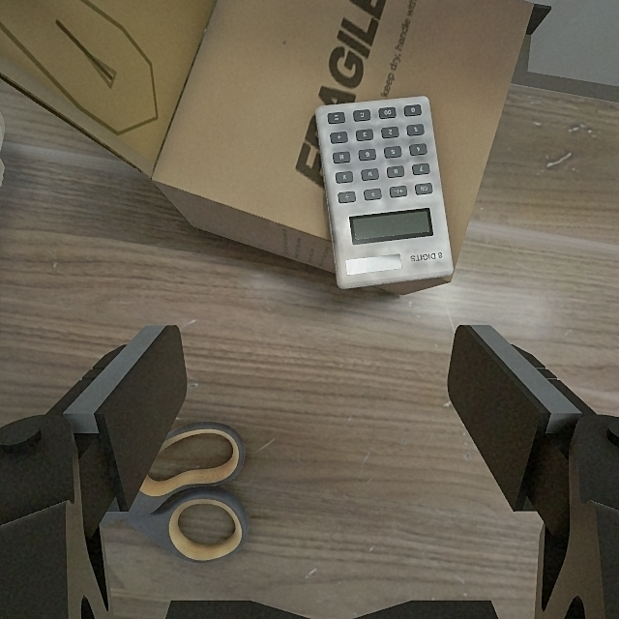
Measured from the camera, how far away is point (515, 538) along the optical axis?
0.261m

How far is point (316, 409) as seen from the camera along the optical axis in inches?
10.31

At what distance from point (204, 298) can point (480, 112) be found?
19.5 centimetres

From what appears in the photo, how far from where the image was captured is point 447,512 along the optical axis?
26.0 centimetres

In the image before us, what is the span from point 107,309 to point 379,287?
186 mm

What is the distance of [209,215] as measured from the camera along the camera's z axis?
0.697 feet

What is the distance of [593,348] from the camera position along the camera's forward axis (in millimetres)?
272

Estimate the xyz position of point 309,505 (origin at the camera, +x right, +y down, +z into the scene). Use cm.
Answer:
(0.0, 13.1, 25.7)

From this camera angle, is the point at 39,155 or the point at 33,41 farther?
the point at 39,155

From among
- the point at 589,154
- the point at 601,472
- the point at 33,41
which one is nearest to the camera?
the point at 601,472

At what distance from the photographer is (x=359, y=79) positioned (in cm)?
18.4

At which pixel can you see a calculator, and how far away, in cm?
[389, 141], 17.9 cm

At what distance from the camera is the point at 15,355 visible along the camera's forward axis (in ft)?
0.843

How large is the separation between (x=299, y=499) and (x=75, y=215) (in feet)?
0.810

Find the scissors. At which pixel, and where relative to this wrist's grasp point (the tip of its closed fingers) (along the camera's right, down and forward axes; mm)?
(162, 520), offset (-95, 121, 141)

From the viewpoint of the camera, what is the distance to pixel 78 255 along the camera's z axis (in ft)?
0.863

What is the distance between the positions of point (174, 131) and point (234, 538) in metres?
0.241

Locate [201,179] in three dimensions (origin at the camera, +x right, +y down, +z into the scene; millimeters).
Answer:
(-51, -61, 181)

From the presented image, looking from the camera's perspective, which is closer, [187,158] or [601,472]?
[601,472]
